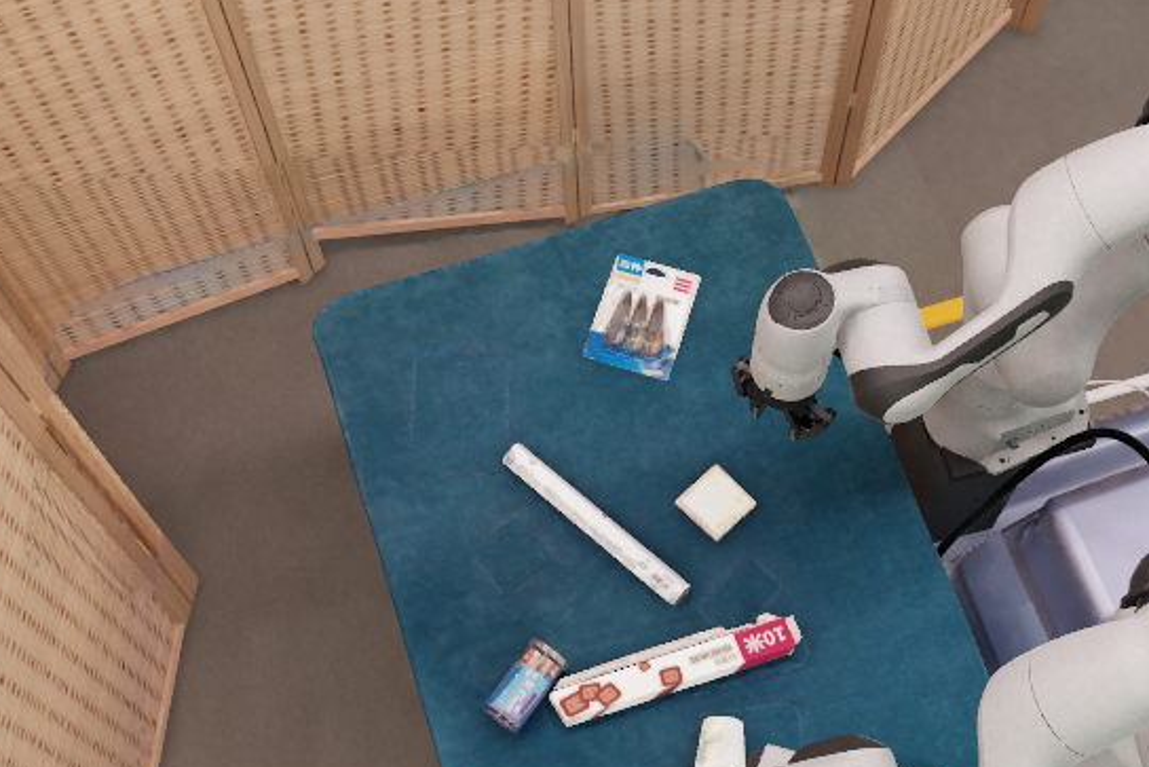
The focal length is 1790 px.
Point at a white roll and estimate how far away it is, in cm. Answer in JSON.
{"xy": [526, 463], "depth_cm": 242.3}
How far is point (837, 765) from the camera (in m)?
1.787
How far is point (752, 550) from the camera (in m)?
2.407
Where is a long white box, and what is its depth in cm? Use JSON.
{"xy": [581, 700], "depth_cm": 229.8}
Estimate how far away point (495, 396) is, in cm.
249.8
